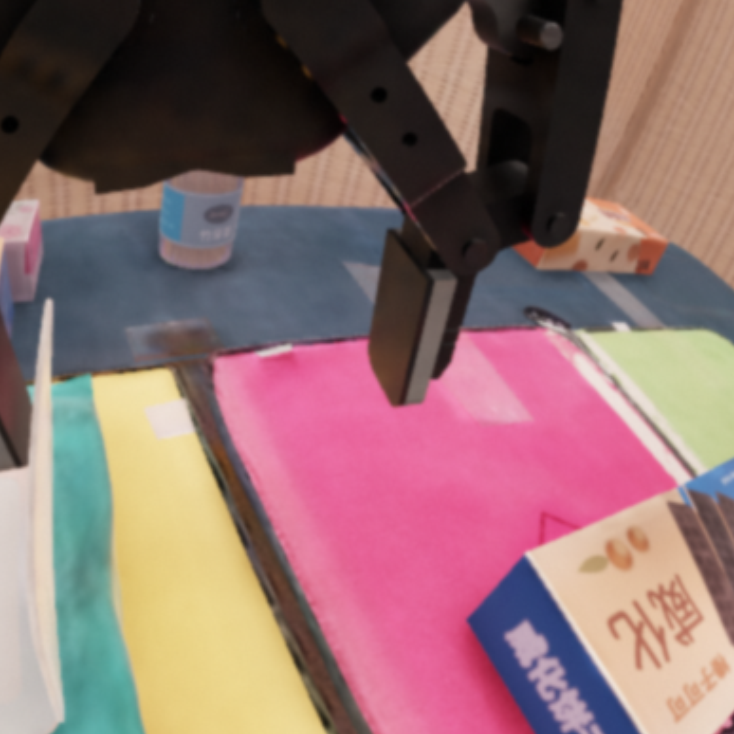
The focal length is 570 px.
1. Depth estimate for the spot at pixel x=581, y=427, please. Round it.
34 cm
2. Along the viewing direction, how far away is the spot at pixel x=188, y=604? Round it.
19 cm
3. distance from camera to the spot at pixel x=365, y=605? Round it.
21 cm
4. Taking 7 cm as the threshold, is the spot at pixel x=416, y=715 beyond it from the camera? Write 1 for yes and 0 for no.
1
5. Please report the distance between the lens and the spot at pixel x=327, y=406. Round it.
29 cm
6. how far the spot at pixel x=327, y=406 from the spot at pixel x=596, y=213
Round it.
44 cm
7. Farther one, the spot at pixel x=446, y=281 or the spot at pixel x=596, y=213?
the spot at pixel x=596, y=213
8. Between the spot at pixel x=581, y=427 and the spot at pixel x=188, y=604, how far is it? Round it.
26 cm
